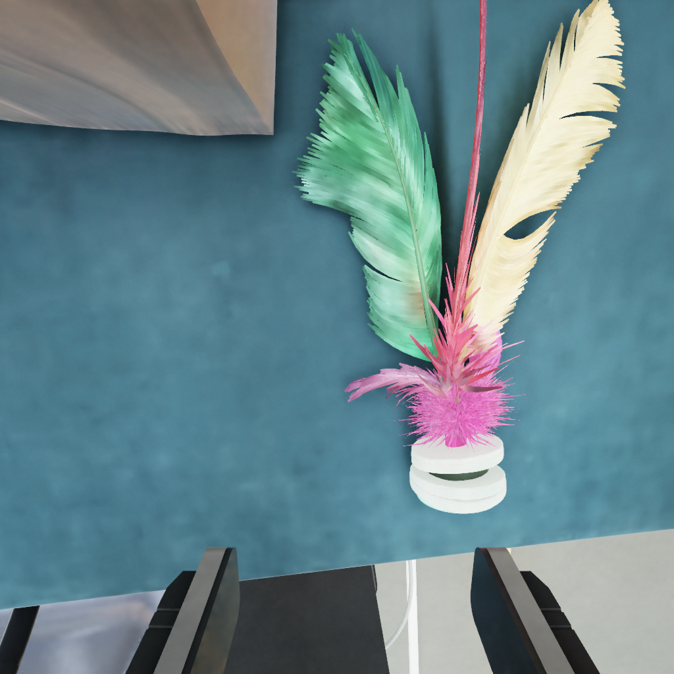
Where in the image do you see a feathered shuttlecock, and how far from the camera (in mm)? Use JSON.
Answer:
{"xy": [543, 164], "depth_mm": 151}

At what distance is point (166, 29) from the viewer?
67 mm

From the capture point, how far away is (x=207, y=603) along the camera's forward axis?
8.9cm

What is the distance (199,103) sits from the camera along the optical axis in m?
0.118

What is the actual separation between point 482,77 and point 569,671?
0.451 feet

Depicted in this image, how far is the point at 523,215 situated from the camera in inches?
6.19

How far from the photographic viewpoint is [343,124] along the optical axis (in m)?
0.152

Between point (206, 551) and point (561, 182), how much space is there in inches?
6.71

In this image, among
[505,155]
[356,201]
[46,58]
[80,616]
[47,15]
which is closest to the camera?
[47,15]

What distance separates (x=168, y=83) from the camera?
99 mm

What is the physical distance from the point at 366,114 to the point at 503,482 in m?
0.152

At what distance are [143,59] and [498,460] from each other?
16.9 cm

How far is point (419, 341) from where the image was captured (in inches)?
6.93

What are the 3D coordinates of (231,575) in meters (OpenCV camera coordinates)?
(-0.026, 0.059, 0.103)

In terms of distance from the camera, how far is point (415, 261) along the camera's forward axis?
167mm

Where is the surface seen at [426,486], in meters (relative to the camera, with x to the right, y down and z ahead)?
(0.037, 0.061, 0.170)

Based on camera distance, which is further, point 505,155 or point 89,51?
point 505,155

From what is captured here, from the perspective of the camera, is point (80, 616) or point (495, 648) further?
point (80, 616)
